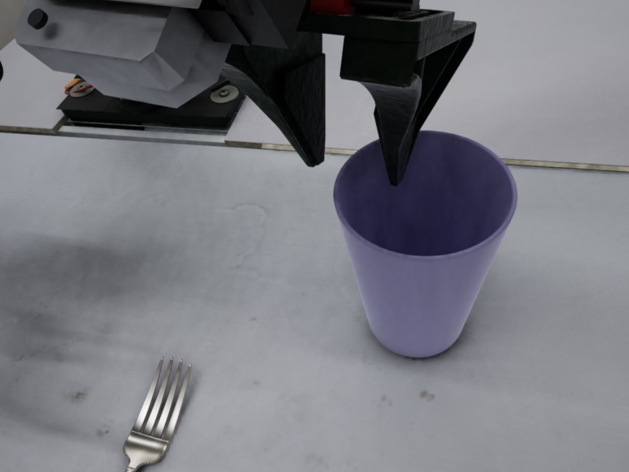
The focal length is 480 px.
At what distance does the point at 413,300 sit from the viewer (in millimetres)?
238

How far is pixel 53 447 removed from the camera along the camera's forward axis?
0.991 feet

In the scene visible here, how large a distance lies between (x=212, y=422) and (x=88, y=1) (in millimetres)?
256

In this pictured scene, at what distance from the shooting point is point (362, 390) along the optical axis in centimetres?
30.0

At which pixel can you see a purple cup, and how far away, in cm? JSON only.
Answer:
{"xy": [459, 224], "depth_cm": 28.7}

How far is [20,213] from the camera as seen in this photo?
0.45m

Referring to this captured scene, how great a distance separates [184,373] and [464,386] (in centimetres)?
18.0

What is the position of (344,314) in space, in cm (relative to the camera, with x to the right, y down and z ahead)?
(2.0, 5.4, 33.5)

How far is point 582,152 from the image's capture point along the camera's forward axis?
39.5 cm

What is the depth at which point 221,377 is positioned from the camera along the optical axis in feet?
1.04

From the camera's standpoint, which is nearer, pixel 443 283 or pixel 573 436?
pixel 443 283

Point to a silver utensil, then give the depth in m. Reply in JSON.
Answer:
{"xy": [150, 450], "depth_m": 0.291}

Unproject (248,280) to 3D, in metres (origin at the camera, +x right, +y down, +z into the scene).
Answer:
(-0.050, 0.033, 0.364)

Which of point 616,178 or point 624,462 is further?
point 616,178

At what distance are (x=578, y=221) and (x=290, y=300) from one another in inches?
8.68

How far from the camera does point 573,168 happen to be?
1.292 ft

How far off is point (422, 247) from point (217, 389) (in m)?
0.16

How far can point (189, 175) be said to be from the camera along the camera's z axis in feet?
1.47

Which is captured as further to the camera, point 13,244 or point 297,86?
point 13,244
